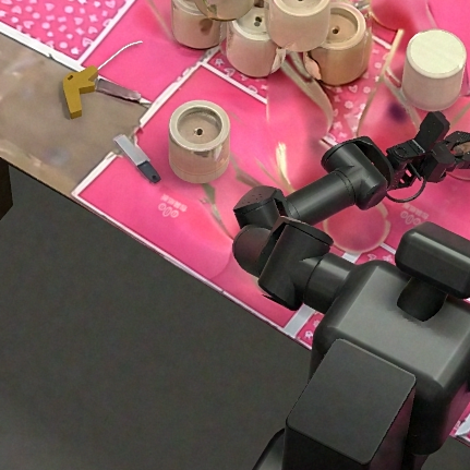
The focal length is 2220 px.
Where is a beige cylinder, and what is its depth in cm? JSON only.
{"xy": [187, 157], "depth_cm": 443.0}
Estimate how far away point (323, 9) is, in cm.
446.8
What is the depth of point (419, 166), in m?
4.34
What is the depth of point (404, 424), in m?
3.58
